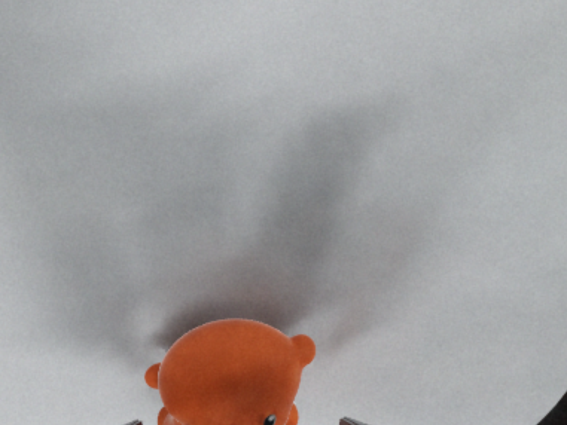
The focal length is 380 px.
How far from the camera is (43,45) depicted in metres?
0.077

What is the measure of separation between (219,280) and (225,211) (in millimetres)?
30

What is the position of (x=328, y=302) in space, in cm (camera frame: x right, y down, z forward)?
(1.5, 3.4, 14.7)

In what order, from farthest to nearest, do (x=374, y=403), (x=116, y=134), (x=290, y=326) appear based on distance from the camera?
1. (x=374, y=403)
2. (x=290, y=326)
3. (x=116, y=134)

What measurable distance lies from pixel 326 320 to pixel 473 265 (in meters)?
0.055

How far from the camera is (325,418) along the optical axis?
0.683ft

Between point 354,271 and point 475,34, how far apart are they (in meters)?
0.077

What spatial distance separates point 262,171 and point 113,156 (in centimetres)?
4.0

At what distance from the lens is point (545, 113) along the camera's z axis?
10.9 centimetres

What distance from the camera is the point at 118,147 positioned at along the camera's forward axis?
0.095 metres

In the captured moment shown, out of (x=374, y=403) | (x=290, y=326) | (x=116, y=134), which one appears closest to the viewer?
(x=116, y=134)

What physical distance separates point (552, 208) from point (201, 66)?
0.375ft

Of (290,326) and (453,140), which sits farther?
(290,326)

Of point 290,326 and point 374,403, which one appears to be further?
point 374,403

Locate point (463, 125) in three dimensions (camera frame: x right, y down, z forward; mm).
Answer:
(45, -22, 108)

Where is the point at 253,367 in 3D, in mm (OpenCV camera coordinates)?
(-10, 48, 119)

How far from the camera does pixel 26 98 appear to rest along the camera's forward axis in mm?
83

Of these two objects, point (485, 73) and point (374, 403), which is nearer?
point (485, 73)

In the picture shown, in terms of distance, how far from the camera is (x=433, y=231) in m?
0.131

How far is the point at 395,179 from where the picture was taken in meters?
0.115

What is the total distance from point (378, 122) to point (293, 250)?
4.8 cm

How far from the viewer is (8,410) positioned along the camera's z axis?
0.169m

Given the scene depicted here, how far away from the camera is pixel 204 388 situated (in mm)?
118
